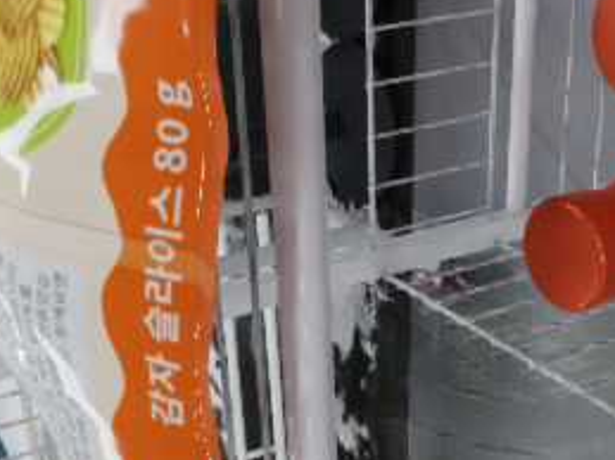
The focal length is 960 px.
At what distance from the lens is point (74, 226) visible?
18.0 cm

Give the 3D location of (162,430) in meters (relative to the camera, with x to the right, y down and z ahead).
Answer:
(-0.028, 0.038, 0.181)

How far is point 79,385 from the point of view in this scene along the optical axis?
0.194 metres

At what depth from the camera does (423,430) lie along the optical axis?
1.864 m

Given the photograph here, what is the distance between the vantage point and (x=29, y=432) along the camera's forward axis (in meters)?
1.324

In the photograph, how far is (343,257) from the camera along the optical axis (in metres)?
0.498

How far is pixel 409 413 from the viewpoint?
1.899 m

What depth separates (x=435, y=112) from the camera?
161.5 centimetres

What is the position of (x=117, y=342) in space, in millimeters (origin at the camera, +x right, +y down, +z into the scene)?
(-36, 22, 181)

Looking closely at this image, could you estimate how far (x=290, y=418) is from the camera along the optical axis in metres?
0.191

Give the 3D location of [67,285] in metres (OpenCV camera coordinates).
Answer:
(-0.047, 0.011, 0.187)

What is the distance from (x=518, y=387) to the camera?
5.148ft
